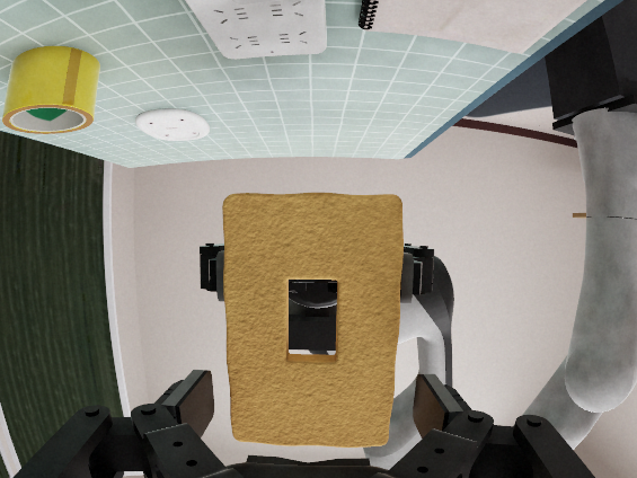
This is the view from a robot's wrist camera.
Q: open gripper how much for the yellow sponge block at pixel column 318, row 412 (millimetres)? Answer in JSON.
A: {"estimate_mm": 72}
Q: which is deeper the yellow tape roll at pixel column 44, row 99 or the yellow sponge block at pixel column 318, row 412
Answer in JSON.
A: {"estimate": "yellow tape roll"}
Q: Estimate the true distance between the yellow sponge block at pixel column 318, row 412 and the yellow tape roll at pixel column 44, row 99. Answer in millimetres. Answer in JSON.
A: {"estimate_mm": 329}
